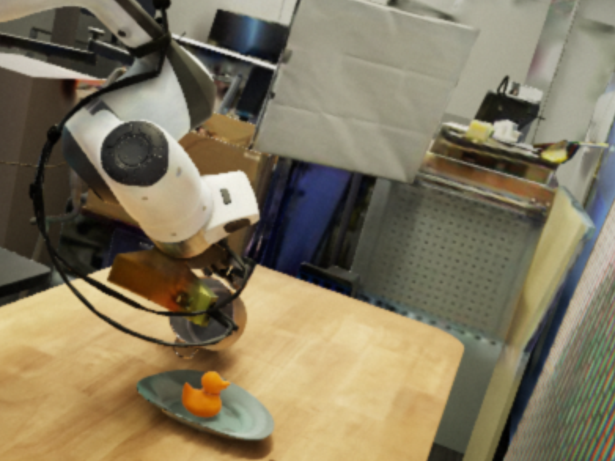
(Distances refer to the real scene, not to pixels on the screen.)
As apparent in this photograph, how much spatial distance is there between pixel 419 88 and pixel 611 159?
758 millimetres

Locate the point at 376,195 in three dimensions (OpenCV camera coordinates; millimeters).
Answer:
(230, -115, 2559)

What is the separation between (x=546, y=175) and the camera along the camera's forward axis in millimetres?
2439

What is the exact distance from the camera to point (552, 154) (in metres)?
2.434

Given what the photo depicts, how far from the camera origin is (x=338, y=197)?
248.2 centimetres

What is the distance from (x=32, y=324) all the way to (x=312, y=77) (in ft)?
4.467

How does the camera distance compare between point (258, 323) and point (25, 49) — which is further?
point (25, 49)

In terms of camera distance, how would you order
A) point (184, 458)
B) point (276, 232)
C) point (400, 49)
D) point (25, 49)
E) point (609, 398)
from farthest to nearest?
point (276, 232) → point (400, 49) → point (25, 49) → point (609, 398) → point (184, 458)

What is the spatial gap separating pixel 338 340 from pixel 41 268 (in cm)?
50.4

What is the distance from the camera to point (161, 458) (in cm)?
79.4

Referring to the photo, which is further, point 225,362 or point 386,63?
point 386,63

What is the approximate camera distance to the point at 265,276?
148.3 centimetres

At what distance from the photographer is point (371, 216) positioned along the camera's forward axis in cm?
257.4

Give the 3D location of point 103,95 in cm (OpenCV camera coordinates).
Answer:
(-22.2, -14.7, 82.1)

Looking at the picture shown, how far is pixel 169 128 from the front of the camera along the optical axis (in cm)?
82.6

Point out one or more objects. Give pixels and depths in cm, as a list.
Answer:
- orange duck toy [197, 406]: 88.3 cm

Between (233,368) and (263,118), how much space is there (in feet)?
4.116

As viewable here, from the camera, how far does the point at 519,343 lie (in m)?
2.296
